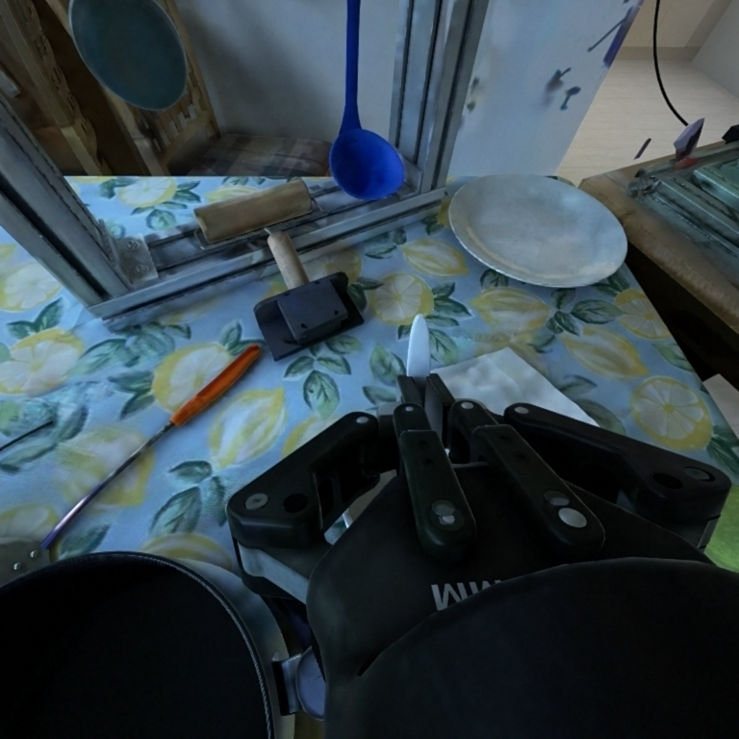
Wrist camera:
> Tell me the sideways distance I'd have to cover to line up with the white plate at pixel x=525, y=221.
20 centimeters to the right
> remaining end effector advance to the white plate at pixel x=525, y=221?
33 centimeters
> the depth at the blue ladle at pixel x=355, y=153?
38 centimeters
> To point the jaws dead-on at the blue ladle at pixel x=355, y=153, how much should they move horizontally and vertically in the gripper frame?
3 centimeters to the left and 17 centimeters up
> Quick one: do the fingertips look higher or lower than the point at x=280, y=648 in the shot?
higher
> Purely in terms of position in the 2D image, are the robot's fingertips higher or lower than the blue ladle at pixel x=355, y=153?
lower
